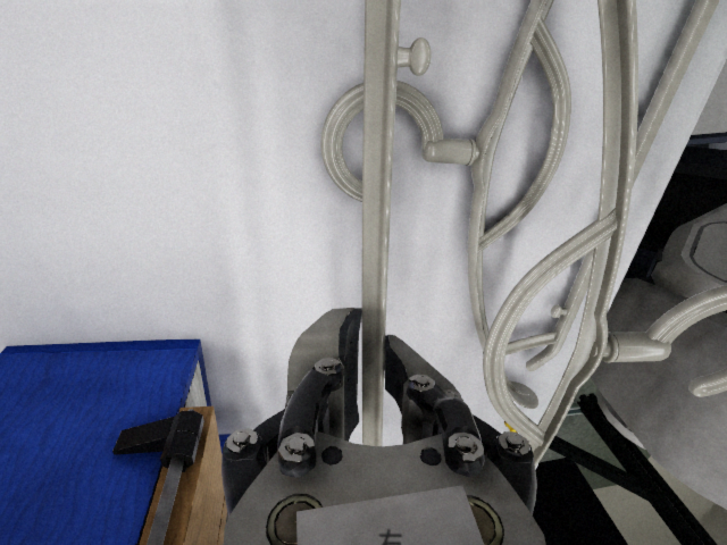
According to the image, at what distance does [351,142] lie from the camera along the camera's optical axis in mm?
204

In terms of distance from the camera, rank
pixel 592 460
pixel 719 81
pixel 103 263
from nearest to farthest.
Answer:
pixel 103 263
pixel 719 81
pixel 592 460

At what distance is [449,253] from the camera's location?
9.97 inches

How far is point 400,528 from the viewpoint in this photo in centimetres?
8.2

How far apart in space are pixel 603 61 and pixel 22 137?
0.801ft

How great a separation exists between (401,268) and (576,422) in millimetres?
1801

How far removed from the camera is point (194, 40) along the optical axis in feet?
0.556

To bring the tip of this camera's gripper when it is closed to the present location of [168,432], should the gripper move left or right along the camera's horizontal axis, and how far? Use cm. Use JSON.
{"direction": "left", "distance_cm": 10.2}

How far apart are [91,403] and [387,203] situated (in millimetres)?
202

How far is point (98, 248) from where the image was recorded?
0.215m

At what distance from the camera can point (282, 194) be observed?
21.5 cm

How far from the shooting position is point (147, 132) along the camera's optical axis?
18.7 cm

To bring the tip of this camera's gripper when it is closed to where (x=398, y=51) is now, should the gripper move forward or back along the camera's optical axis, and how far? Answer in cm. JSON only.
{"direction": "back", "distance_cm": 6.6}

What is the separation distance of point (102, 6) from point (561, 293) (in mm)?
319

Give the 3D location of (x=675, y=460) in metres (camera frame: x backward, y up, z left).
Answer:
(-0.351, -0.175, -0.291)

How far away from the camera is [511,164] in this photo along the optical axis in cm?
22.4

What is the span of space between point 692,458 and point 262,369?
382 millimetres

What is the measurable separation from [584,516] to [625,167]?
201.6 cm

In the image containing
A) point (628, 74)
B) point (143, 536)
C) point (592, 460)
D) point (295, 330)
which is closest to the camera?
point (628, 74)

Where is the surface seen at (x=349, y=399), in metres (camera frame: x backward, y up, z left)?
(-0.161, -0.054, 0.006)

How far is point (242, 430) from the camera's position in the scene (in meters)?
0.115

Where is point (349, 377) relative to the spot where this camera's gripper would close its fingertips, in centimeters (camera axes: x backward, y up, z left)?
(2.4, -1.1, 1.0)

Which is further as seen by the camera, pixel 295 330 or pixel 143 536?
pixel 295 330

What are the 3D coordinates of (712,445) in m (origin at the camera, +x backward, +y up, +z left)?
(-0.315, -0.145, -0.292)

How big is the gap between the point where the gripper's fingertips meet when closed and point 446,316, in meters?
0.118

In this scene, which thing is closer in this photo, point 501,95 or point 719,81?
point 501,95

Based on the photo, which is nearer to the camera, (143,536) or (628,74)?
(628,74)
